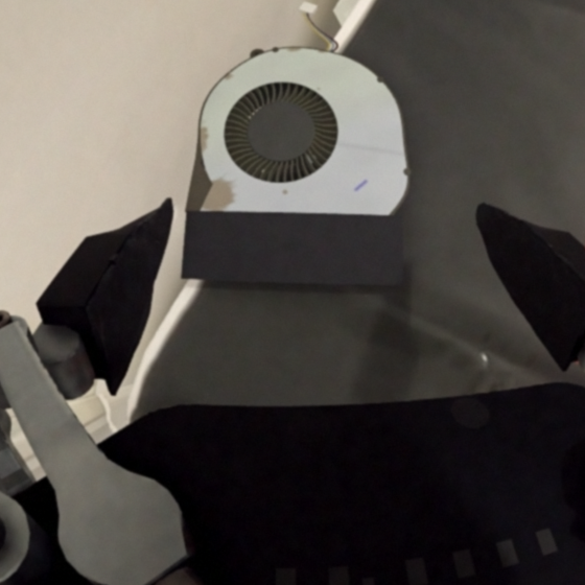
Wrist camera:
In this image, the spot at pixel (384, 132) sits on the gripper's right.
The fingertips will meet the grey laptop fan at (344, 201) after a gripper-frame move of 0.4 inches to the right, 0.3 inches down and 0.7 inches forward.
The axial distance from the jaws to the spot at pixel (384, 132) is 1.4 inches.
